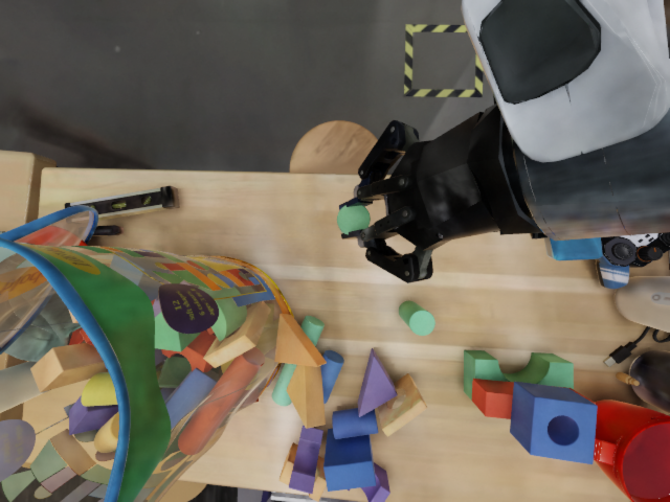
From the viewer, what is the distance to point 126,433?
5.21 inches

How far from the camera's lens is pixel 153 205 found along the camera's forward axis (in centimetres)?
42.2

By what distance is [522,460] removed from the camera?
1.260ft

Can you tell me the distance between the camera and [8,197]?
0.461 metres

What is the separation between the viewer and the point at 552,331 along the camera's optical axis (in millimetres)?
387

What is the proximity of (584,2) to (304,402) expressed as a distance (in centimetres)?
41.8

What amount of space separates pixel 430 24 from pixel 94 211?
6.728 feet

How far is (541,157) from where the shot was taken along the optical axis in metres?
0.083

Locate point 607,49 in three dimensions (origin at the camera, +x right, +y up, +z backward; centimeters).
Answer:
(7.6, 5.6, -6.1)

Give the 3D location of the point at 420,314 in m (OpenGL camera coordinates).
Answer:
(0.128, -0.095, -0.331)

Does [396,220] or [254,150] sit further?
[254,150]

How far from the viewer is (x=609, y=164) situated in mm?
73

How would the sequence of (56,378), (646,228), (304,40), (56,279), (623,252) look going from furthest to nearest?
(304,40) → (623,252) → (56,378) → (56,279) → (646,228)

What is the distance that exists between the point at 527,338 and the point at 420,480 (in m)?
0.316

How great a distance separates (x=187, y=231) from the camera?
43.4 cm

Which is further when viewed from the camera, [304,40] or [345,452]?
[304,40]

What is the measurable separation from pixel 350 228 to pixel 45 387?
1.377 feet
